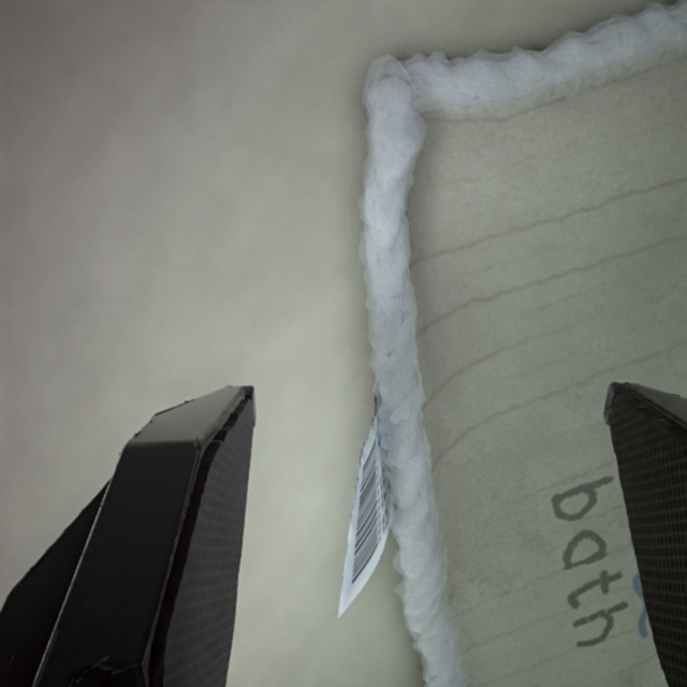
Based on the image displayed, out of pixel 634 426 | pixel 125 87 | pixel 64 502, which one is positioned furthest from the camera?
pixel 64 502

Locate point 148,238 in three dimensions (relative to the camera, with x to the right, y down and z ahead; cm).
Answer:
(-3.5, -1.9, 14.8)

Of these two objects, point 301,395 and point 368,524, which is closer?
point 368,524

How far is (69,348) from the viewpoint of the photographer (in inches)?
5.96

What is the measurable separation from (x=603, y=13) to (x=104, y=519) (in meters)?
0.14

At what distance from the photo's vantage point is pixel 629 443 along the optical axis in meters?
0.10

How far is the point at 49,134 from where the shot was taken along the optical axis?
0.14m

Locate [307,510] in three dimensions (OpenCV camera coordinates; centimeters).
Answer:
(-0.8, 3.6, 17.7)

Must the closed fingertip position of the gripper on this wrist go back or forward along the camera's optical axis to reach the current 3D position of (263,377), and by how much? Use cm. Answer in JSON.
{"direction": "forward", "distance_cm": 5.5}

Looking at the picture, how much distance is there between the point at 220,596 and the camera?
0.08 metres

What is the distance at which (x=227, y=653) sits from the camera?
0.09 metres

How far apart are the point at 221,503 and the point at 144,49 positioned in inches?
3.43

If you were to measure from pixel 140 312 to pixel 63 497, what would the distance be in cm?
4.0

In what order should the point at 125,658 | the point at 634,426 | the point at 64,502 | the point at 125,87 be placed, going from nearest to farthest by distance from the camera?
the point at 125,658 → the point at 634,426 → the point at 125,87 → the point at 64,502

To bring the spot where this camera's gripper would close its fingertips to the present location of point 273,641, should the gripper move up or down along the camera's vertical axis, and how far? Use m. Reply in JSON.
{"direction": "down", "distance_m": 0.059}

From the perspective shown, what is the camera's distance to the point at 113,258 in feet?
0.48

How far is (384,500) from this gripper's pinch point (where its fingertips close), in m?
0.05

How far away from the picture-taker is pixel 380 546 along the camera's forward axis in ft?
0.50

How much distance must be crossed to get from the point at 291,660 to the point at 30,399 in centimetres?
8.5

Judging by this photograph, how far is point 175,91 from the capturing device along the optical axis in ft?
0.46

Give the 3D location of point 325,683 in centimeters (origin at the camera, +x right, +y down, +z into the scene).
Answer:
(-0.4, 8.0, 19.4)

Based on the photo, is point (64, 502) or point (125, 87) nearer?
point (125, 87)

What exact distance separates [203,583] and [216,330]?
0.09 meters

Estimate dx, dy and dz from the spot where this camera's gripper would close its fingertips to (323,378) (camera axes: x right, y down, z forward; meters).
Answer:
(-0.015, 0.000, 0.058)

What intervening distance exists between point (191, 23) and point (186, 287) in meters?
0.05

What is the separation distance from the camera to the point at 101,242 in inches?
5.76

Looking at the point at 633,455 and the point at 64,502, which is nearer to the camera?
the point at 633,455
